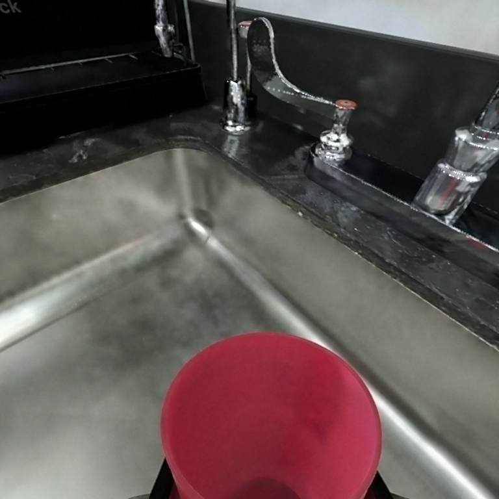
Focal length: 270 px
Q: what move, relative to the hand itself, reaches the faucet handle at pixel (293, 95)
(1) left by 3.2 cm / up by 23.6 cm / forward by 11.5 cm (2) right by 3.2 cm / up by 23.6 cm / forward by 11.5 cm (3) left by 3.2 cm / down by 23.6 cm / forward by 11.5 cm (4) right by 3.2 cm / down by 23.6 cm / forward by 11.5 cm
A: (2) right by 3.2 cm / up by 23.6 cm / forward by 11.5 cm
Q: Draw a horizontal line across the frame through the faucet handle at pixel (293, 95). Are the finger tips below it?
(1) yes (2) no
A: (1) yes
